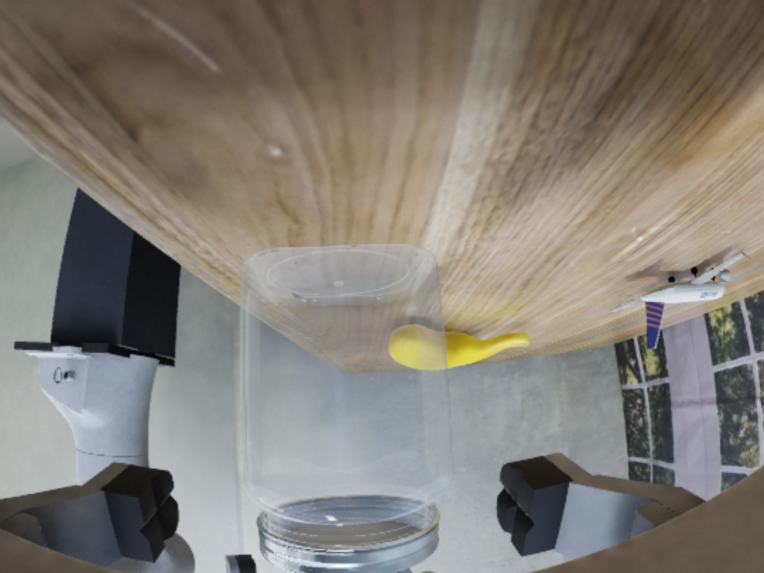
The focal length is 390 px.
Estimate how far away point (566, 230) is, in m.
0.144
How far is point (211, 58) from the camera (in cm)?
6.3
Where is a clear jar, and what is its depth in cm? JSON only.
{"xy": [335, 311], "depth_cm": 14.2}
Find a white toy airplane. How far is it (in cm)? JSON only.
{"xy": [658, 298], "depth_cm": 19.7}
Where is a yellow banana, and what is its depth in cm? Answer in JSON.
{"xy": [461, 343], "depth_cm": 36.3}
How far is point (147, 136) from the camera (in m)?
0.082
